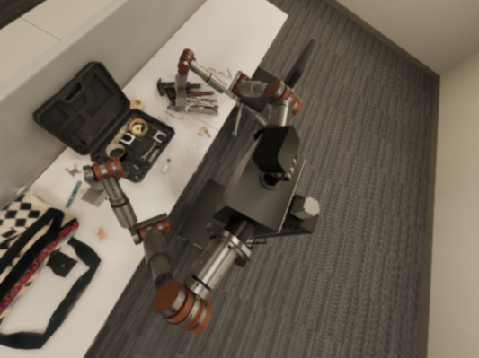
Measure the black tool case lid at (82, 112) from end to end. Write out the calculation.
Real size ≈ 36.9 cm
Edge pixels: (56, 137), (116, 82)
Size in the image = √((116 − 56)² + (137 − 82)²) = 81 px
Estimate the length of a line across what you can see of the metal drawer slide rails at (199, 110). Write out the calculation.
Real size ≈ 28.0 cm
Edge pixels: (170, 108), (217, 112)
Size in the image = √((217 − 170)² + (112 − 108)²) = 47 px
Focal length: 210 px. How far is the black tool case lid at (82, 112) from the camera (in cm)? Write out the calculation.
Distance from the camera = focal length × real size ÷ size in the image = 210 × 36.9 ÷ 81 = 95.7 cm
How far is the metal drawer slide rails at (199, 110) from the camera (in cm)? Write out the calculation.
Distance from the camera = focal length × real size ÷ size in the image = 210 × 28.0 ÷ 47 = 125.1 cm
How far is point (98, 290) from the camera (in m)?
0.92
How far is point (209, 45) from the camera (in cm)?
151.9
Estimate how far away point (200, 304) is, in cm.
59.1
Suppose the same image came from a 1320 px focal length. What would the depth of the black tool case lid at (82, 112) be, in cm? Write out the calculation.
Distance from the camera = focal length × real size ÷ size in the image = 1320 × 36.9 ÷ 81 = 601.3 cm
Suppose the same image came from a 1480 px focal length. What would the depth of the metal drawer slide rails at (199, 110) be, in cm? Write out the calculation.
Distance from the camera = focal length × real size ÷ size in the image = 1480 × 28.0 ÷ 47 = 881.7 cm
